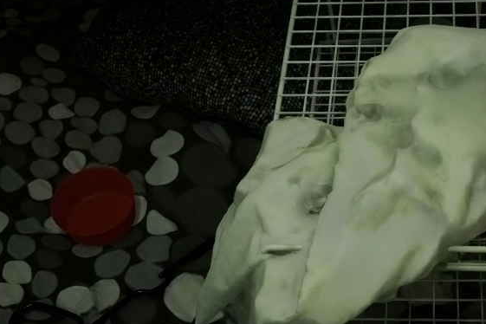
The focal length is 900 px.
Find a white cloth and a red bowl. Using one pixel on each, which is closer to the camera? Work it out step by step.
White cloth: at (405, 159), depth ≈ 80.2 cm
Red bowl: at (95, 212), depth ≈ 131.9 cm
Comparison: 80.2 < 131.9
Answer: white cloth
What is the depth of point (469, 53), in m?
0.88
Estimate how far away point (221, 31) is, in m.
1.38
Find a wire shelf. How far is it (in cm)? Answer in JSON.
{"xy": [479, 4], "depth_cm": 125.5}
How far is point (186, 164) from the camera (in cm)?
133.2
